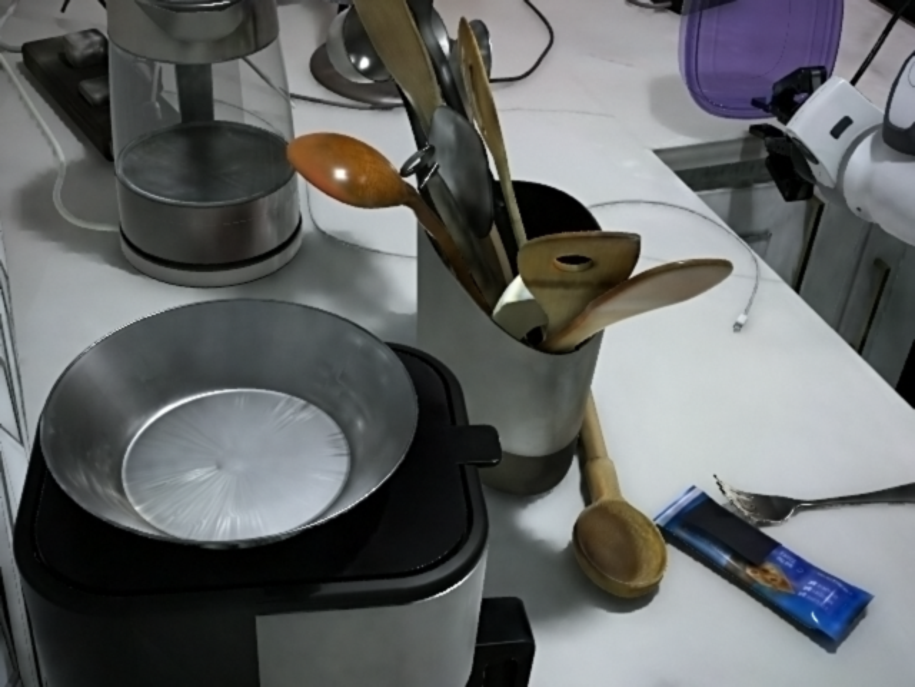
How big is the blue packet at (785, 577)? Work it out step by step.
Actual span ≈ 13.5 cm
Edge pixels: (669, 506), (854, 620)
Span in the image = √((854 − 669)² + (620 − 506)²) = 217 px
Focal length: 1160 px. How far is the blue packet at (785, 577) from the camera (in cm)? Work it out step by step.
Depth = focal length × actual span ÷ span in the image = 1160 × 13.5 ÷ 217 = 72.2 cm
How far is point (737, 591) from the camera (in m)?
0.733
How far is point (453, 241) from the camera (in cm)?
72.9
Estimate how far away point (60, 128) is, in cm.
116.2
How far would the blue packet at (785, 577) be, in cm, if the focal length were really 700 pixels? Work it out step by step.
Depth = focal length × actual span ÷ span in the image = 700 × 13.5 ÷ 217 = 43.5 cm
